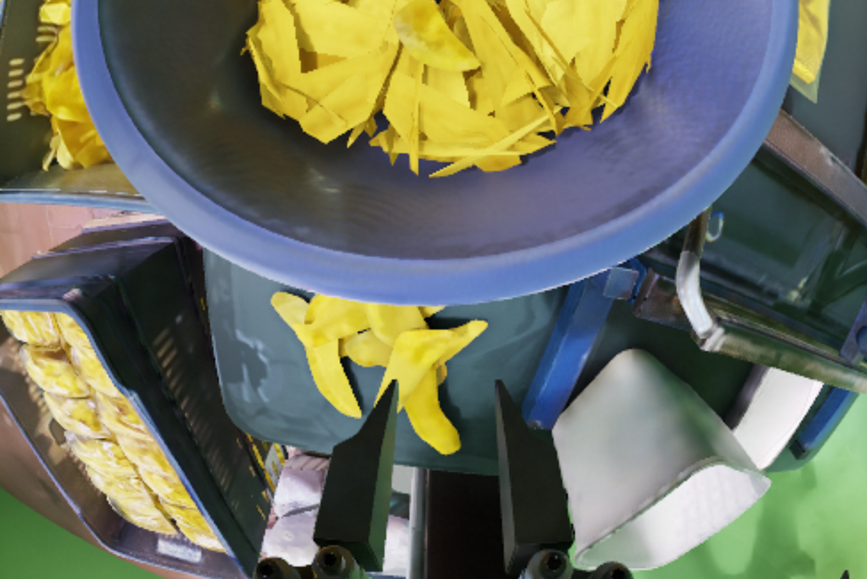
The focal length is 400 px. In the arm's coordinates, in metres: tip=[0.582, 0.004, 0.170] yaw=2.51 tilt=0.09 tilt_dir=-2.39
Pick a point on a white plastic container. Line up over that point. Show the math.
White plastic container: at (686, 471)
Going straight down, the gripper lands at: (447, 235)
Gap right in the image ≈ 0.137 m
Gap up in the image ≈ -0.091 m
Image right, in the arm's axes = (cos(yaw), sin(yaw)) = (cos(2.51), sin(2.51)) = (-0.807, 0.590)
Image up, in the arm's axes = (-sin(yaw), cos(yaw)) = (-0.590, -0.807)
Move = gap right × image right + gap up × image up = 0.137 × (-0.807, 0.590) + (-0.091) × (-0.590, -0.807) = (-0.057, 0.154) m
New position = tip + move = (0.582, 0.004) + (-0.057, 0.154) = (0.525, 0.158) m
Length of the move = √((-0.057)² + 0.154²) = 0.164 m
Lined up already (within 0.02 m)? 0.164 ≥ 0.02, so no
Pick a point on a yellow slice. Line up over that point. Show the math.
Yellow slice: at (413, 366)
Going straight down, the gripper lands at: (447, 235)
Gap right in the image ≈ -0.026 m
Gap up in the image ≈ -0.087 m
Image right, in the arm's axes = (cos(yaw), sin(yaw)) = (cos(2.51), sin(2.51)) = (-0.807, 0.590)
Image up, in the arm's axes = (-sin(yaw), cos(yaw)) = (-0.590, -0.807)
Move = gap right × image right + gap up × image up = -0.026 × (-0.807, 0.590) + (-0.087) × (-0.590, -0.807) = (0.072, 0.055) m
New position = tip + move = (0.582, 0.004) + (0.072, 0.055) = (0.654, 0.059) m
Length of the move = √(0.072² + 0.055²) = 0.091 m
Lined up already (within 0.02 m)? 0.091 ≥ 0.02, so no
